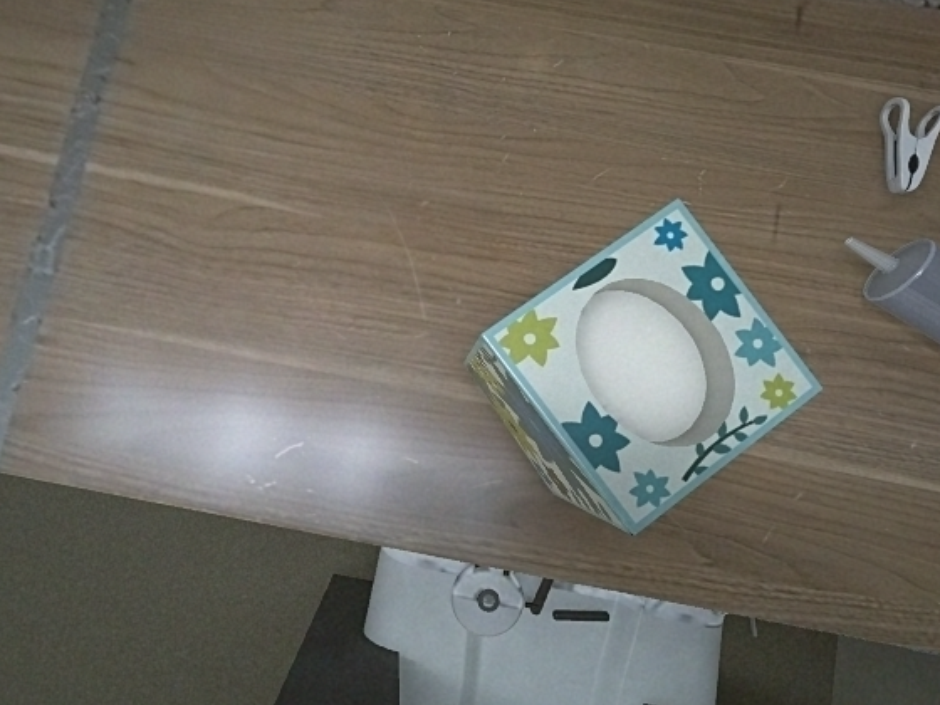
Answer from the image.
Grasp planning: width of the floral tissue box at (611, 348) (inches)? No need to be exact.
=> 6 inches, roughly.
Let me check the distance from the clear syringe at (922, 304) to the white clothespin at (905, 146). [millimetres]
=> The distance is about 120 millimetres.
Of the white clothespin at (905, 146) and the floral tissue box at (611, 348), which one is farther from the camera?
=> The white clothespin is deeper.
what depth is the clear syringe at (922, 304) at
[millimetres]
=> That's 350 millimetres.
